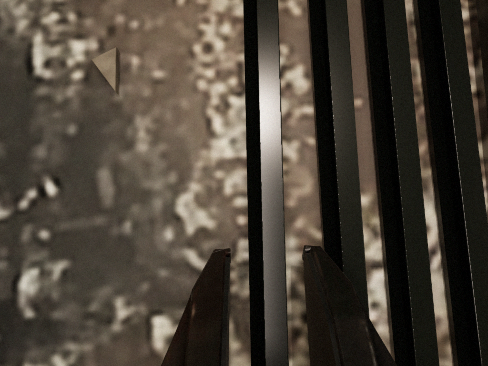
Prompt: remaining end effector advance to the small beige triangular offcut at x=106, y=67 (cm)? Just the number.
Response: 6.6

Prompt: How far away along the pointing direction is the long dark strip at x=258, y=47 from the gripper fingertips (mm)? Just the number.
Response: 66

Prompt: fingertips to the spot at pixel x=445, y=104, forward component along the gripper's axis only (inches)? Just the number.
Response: 2.1

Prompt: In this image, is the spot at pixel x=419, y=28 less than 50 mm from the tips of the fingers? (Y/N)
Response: N

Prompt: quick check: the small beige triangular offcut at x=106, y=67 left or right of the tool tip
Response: left

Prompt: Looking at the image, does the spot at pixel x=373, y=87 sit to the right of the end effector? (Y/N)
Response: Y

